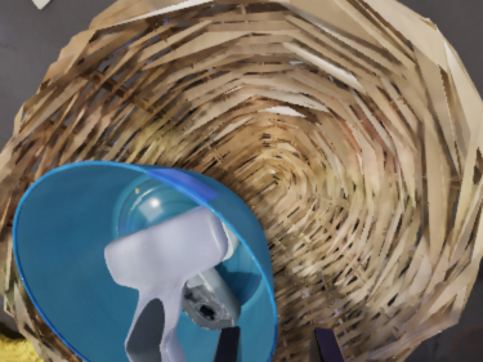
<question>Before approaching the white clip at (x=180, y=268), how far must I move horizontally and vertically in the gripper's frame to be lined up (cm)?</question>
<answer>4.1 centimeters left and 1.3 centimeters up</answer>
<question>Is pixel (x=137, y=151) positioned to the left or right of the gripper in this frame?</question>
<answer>Left</answer>
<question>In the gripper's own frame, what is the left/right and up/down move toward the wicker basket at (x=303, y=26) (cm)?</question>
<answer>0.7 centimeters right and 9.9 centimeters up</answer>
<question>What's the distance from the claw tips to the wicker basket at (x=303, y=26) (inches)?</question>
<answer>~4.0 inches</answer>
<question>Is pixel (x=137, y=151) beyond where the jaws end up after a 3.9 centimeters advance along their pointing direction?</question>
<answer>Yep</answer>
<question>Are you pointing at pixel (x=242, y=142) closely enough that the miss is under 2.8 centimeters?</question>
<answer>Nope</answer>
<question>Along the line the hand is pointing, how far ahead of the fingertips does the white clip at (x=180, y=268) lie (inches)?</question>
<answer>~1.3 inches</answer>
